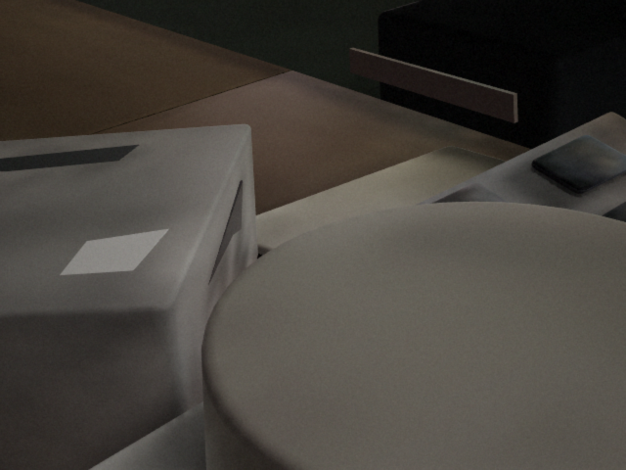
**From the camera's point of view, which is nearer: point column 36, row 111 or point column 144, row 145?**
Point column 144, row 145

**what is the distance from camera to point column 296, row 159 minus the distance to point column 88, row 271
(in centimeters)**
14.6 centimetres

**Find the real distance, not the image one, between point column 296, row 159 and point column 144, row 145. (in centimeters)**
9.7 centimetres

